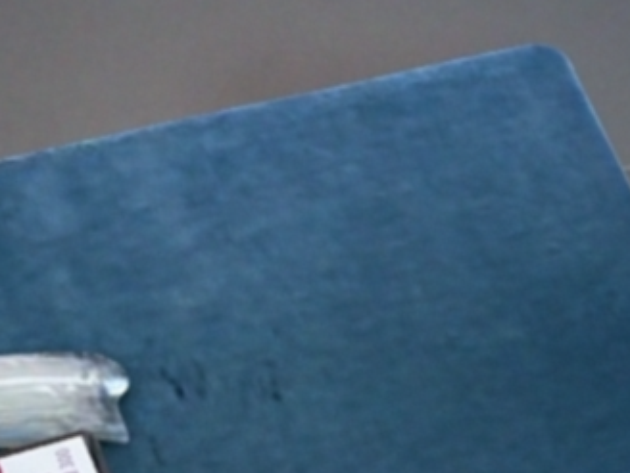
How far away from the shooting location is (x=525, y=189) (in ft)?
5.04

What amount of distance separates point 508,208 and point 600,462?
0.18m

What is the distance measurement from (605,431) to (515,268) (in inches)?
4.63

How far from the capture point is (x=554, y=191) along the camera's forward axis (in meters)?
1.54

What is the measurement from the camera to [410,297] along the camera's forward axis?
1.49 meters

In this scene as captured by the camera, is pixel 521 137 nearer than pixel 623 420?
No

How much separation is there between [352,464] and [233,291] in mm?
130

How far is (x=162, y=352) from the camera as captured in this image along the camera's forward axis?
1.46m

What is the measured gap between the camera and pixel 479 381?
1.45 meters

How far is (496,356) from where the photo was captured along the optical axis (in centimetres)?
146.2

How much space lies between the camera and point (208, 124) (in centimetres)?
156.0

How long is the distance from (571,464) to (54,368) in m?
0.28

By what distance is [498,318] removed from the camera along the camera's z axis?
1478mm

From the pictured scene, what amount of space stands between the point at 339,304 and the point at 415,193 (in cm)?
9.2

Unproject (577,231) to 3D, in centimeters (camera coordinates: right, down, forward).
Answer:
(14.8, -0.3, 151.9)

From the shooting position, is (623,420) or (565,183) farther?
(565,183)

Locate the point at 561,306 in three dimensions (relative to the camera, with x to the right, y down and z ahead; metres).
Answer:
(0.136, 0.039, 1.485)

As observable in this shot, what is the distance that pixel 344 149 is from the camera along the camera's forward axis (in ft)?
5.09

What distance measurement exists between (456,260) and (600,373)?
0.11 meters

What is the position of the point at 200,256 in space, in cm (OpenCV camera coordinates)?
(-6.4, 1.1, 149.8)
